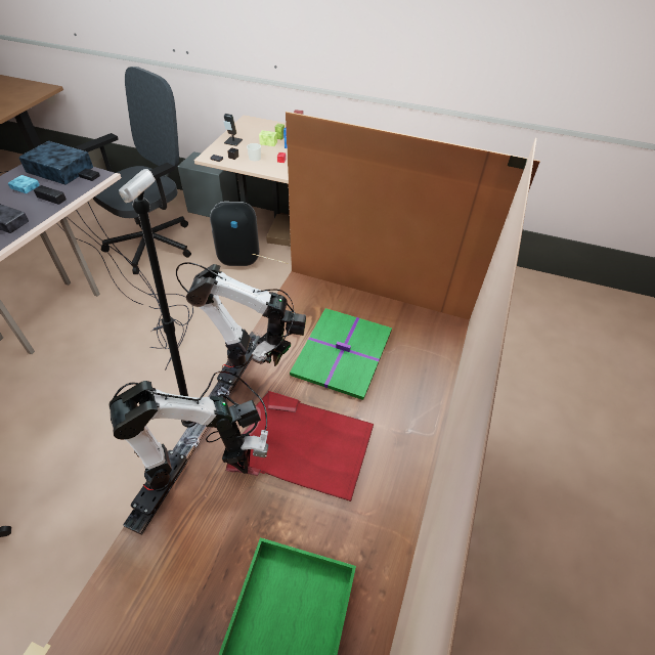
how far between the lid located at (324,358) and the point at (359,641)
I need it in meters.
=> 0.91 m
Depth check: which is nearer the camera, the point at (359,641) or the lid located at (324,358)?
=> The point at (359,641)
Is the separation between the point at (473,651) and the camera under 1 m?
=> No
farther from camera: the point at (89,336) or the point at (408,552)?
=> The point at (89,336)
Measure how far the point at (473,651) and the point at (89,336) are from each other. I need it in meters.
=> 2.56 m
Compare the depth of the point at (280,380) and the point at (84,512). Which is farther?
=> The point at (84,512)
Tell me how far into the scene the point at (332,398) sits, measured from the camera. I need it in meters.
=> 1.71 m
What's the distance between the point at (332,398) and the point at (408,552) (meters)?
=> 0.56 m
